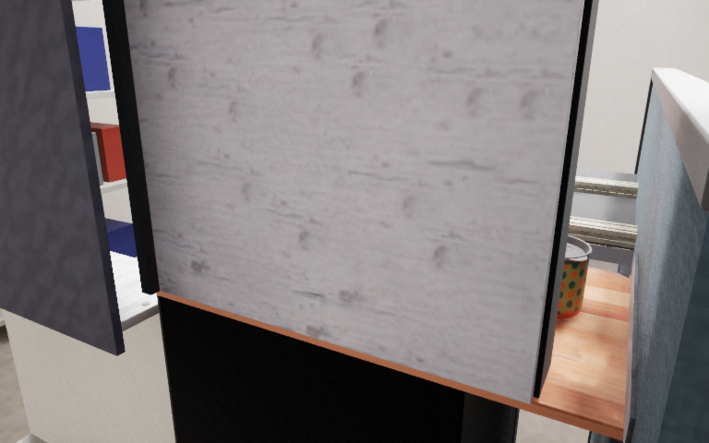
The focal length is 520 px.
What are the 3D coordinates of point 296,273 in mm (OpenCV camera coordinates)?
(-47, 42, 420)

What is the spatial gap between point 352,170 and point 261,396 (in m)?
0.253

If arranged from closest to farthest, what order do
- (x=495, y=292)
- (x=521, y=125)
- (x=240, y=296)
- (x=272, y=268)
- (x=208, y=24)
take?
(x=521, y=125) → (x=495, y=292) → (x=208, y=24) → (x=272, y=268) → (x=240, y=296)

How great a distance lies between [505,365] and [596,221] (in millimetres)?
423

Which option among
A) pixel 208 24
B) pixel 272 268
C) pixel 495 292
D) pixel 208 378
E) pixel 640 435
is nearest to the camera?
pixel 640 435

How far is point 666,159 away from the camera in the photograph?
38.4 centimetres

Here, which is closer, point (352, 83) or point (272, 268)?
point (352, 83)

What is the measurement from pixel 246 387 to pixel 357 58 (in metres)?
0.328

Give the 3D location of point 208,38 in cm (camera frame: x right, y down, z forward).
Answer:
(-11.3, -14.2, 39.9)

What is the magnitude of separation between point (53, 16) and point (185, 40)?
0.301ft

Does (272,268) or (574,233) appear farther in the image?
(574,233)

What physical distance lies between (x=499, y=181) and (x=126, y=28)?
1.106ft

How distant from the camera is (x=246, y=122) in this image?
0.404 m

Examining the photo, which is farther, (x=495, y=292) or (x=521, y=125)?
(x=495, y=292)

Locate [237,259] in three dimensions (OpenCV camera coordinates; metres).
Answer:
(-0.101, 0.033, 0.449)

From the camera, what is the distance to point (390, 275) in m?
0.377

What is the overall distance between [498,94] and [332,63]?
0.378 ft

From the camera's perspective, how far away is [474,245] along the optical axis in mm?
338

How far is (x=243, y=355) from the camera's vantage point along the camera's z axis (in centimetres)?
48.9

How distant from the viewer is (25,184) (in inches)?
17.90

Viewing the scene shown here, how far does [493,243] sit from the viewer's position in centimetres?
33.1

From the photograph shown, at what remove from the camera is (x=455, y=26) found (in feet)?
1.006

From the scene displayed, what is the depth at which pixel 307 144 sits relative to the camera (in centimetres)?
38.1
